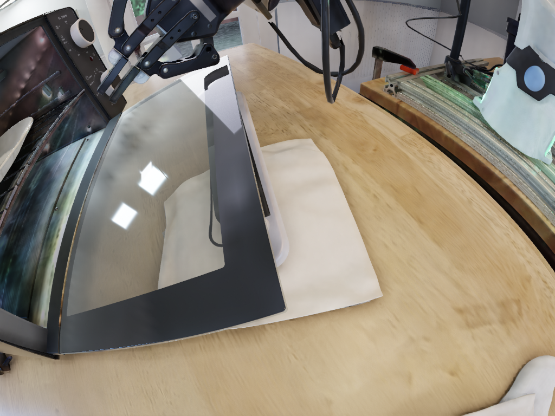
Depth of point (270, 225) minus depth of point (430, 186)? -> -2.0 inches
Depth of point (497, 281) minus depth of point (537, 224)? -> -3.9 inches
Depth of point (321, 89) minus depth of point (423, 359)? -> 7.8 inches
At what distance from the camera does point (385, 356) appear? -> 4.7 inches
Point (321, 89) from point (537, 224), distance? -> 15.7 inches
